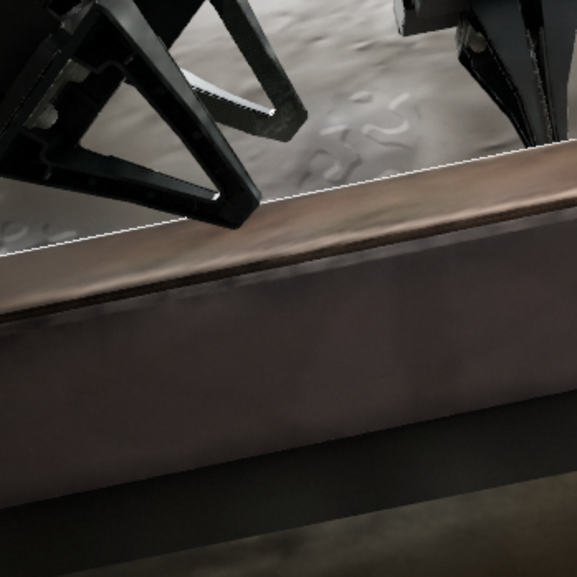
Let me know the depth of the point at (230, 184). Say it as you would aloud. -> four hundred five millimetres
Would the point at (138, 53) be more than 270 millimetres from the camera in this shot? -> yep
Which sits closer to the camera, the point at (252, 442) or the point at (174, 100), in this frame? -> the point at (174, 100)
